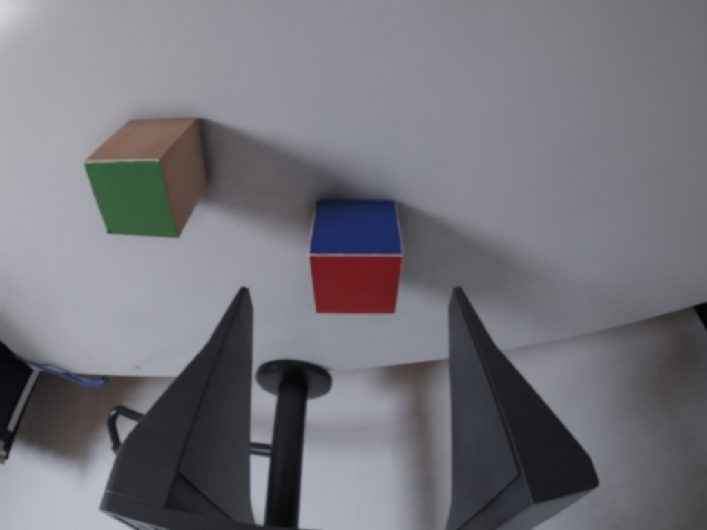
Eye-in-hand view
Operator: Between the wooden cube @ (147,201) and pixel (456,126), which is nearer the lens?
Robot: It looks like the wooden cube @ (147,201) is nearer.
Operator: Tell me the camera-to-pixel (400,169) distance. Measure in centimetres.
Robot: That's 17cm.
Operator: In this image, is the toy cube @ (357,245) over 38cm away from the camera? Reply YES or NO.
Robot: NO
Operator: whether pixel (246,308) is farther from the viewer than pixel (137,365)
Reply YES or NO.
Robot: NO
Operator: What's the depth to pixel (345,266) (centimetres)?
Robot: About 16cm.
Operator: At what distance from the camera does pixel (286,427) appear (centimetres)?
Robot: About 26cm from the camera.
